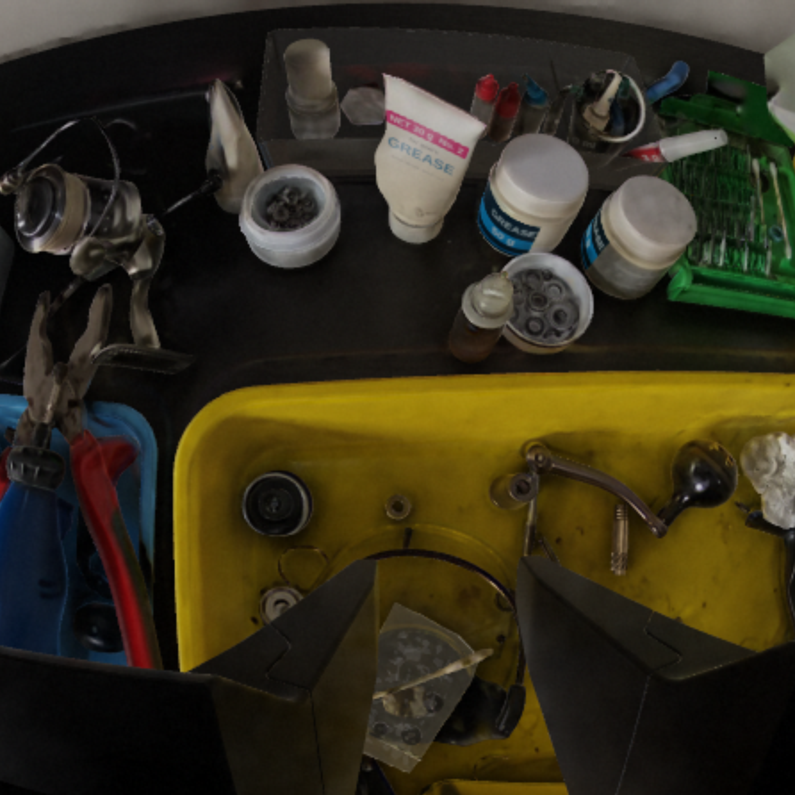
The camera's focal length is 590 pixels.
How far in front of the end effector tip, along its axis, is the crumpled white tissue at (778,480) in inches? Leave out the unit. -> 5.4
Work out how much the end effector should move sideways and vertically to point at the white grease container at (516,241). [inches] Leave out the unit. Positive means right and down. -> (+1.9, -3.1)
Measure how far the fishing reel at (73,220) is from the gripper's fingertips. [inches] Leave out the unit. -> 8.4
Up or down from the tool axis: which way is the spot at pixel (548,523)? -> down
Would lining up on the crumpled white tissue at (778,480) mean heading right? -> Yes
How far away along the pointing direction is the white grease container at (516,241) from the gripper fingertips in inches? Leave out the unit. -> 7.6
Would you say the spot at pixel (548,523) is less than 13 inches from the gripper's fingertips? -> Yes
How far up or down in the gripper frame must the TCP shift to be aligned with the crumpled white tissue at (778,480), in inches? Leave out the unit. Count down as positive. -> +1.2
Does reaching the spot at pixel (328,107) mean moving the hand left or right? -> left
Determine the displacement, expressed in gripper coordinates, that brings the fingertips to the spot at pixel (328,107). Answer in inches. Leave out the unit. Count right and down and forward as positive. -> (-1.8, -6.0, +8.2)
